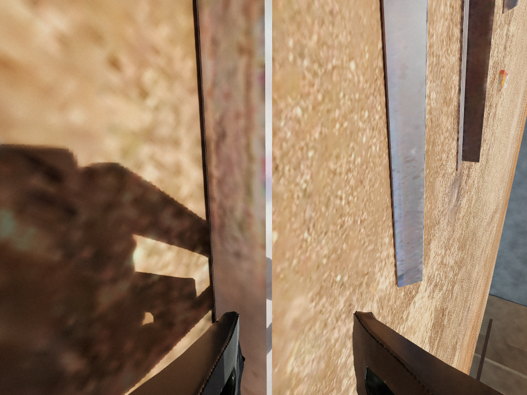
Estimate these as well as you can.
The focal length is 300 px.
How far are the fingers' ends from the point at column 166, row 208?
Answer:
approximately 5.1 centimeters
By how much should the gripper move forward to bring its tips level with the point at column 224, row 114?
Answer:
approximately 0.9 centimeters
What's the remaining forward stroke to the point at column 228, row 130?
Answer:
approximately 0.8 centimeters
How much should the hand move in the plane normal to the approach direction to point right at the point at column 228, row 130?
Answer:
left by 1.8 centimeters, then up by 5.6 centimeters
